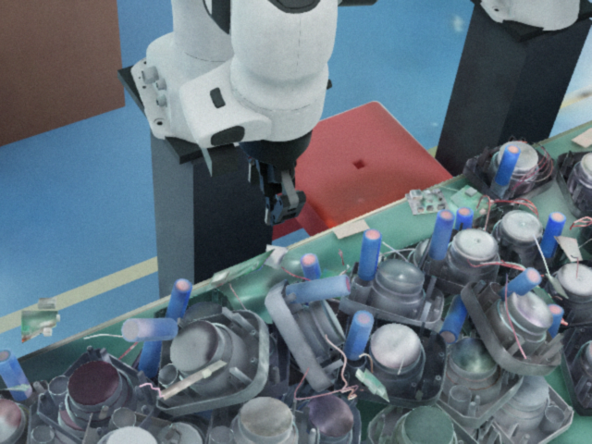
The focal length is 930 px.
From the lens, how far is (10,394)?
3.266ft

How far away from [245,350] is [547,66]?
0.931 metres

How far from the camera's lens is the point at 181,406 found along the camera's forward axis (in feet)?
2.847

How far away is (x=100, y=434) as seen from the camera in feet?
2.866

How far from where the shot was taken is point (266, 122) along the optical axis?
2.711 ft

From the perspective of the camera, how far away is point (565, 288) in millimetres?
1111

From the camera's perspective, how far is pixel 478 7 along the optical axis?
5.138ft

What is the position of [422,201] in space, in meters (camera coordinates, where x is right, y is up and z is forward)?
(0.170, 0.028, 1.254)

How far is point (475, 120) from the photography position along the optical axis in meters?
1.709

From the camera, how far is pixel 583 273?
1128 millimetres

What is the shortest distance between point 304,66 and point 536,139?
107.2cm

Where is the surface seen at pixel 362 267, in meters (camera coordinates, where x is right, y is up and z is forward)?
(0.073, -0.050, 1.027)

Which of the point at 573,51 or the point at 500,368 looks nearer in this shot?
the point at 500,368

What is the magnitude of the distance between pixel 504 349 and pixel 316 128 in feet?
2.878

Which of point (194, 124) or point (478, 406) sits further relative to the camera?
point (478, 406)

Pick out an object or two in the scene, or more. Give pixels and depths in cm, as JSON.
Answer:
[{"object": "green board", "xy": [221, 276], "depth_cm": 111.5}]

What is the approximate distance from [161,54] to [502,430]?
26.21 inches

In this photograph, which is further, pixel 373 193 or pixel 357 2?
pixel 373 193
